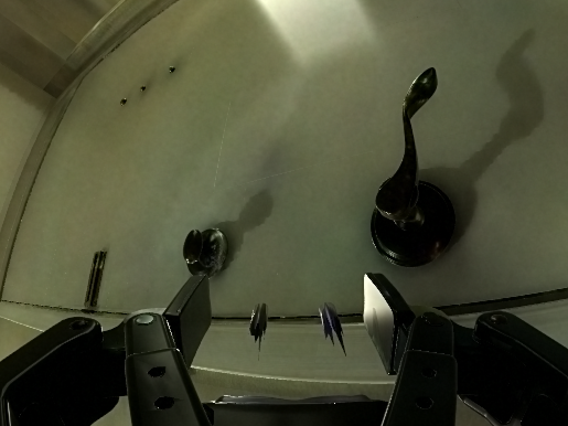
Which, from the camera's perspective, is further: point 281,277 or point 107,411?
point 281,277

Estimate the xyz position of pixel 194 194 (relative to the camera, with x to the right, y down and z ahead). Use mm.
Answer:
(-105, -22, 379)

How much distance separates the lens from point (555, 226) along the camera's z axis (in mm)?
176

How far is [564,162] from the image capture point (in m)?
0.186

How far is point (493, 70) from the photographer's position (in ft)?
0.808

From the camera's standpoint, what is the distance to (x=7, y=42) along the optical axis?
968mm

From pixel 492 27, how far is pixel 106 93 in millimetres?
895

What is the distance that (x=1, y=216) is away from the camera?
3.439 feet

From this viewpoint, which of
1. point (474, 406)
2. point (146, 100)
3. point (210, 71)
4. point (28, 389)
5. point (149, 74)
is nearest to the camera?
point (28, 389)

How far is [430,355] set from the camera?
0.056 metres

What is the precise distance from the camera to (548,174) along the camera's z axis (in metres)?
0.191

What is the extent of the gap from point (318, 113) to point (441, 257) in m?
0.195

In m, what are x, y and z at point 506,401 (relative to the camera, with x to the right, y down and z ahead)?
(0.063, 0.052, 0.066)

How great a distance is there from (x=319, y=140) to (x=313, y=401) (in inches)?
11.13

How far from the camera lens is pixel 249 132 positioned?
374mm

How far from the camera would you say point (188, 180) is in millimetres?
398

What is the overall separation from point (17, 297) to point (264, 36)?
2.727 feet

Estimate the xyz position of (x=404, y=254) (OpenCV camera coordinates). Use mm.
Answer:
(84, 28, 218)

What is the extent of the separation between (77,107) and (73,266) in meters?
0.716

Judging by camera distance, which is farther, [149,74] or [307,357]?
[149,74]

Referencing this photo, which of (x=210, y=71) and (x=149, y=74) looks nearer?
(x=210, y=71)

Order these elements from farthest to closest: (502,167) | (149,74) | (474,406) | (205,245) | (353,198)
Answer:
(149,74) > (205,245) > (353,198) > (502,167) > (474,406)

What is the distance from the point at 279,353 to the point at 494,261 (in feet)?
0.556
